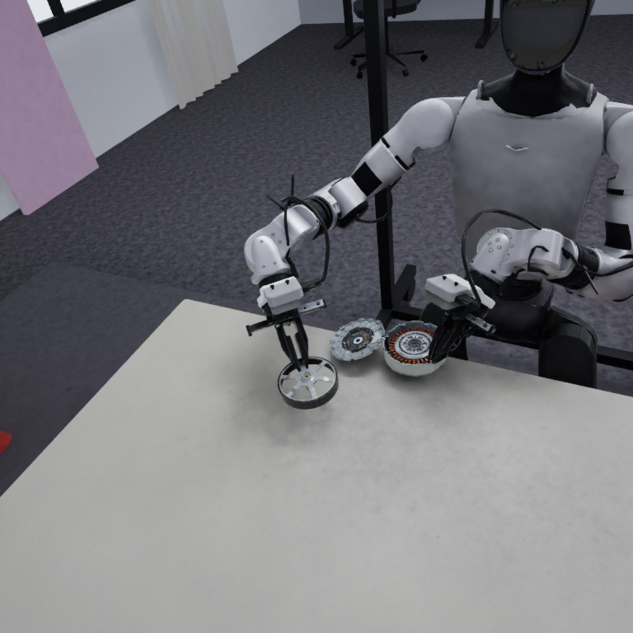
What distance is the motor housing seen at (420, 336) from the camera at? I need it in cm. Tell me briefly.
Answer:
About 80.9 cm.
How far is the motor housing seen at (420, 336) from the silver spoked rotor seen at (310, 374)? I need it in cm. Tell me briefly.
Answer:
It's about 19.2 cm.
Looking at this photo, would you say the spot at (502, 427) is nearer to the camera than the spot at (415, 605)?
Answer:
no
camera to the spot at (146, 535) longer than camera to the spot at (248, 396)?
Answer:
no
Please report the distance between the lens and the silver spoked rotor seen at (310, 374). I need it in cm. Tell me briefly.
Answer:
It's about 73.4 cm away.
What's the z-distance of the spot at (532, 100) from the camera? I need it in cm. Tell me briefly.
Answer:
71.6 cm.
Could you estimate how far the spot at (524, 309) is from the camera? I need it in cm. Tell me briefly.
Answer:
It's about 94.5 cm away.
